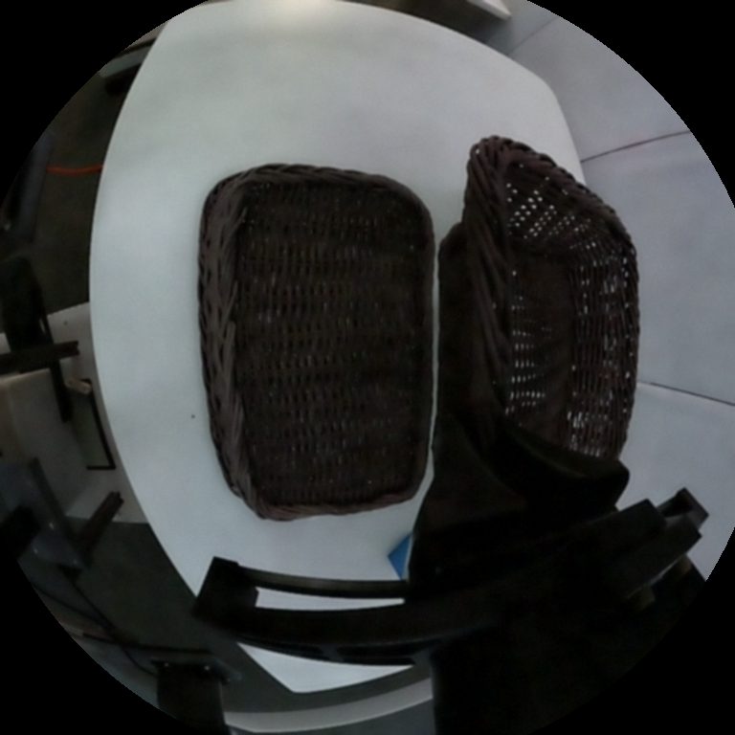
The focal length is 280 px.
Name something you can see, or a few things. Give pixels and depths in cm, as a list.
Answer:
- dark brown basket (357, 499): 19.2 cm

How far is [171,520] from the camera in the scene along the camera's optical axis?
20.5cm

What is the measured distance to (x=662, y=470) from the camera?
0.24 m

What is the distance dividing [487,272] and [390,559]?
33.5cm

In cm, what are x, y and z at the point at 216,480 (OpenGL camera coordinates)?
(-14.0, -10.6, -21.6)

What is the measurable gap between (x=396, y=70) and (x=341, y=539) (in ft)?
1.83

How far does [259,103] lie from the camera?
164mm

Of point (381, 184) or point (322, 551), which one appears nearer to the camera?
point (381, 184)

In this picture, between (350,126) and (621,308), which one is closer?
(621,308)

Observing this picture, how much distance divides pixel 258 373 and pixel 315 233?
95mm

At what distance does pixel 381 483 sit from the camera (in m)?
0.20

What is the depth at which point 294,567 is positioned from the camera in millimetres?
256

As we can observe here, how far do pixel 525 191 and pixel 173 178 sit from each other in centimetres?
26.8

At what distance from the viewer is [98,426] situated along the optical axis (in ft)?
1.21

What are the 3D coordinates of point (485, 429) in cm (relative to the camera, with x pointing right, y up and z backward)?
(4.4, -2.3, -9.4)

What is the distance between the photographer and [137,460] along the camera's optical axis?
7.38 inches

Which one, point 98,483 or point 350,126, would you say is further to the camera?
point 98,483

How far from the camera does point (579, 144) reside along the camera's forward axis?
0.930 feet
